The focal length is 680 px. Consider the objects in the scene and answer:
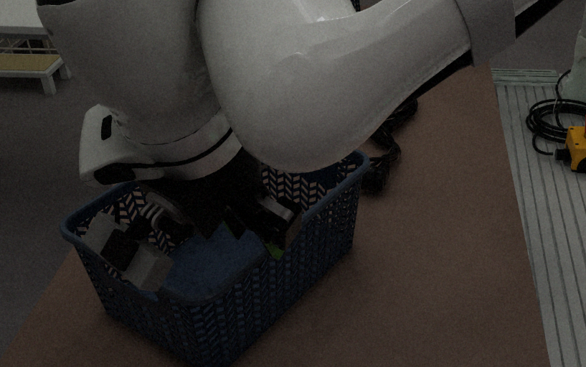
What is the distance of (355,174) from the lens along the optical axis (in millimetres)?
786

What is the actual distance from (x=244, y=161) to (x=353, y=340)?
30.8 cm

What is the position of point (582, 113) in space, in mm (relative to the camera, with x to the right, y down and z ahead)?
(583, -140, 1362)

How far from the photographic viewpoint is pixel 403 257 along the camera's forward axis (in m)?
0.859

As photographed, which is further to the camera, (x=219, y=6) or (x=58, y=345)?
(x=58, y=345)

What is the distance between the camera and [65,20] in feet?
1.251

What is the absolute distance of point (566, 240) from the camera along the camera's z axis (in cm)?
106.9

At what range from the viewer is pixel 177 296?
0.636 m

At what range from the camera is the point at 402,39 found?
0.353 metres

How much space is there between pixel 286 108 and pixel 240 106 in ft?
0.087

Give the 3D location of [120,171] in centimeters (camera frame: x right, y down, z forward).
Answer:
(-12.7, -0.9, 50.8)

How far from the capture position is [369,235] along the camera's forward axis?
35.45 inches

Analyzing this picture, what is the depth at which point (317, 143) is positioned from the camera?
36.8 cm

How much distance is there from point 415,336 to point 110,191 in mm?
380

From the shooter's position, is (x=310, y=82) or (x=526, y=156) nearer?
(x=310, y=82)

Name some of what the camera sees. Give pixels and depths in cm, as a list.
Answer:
- black coiled cable [370, 183]: 96.1 cm

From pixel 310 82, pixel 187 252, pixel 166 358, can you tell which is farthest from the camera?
pixel 187 252

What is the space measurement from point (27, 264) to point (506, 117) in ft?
5.473
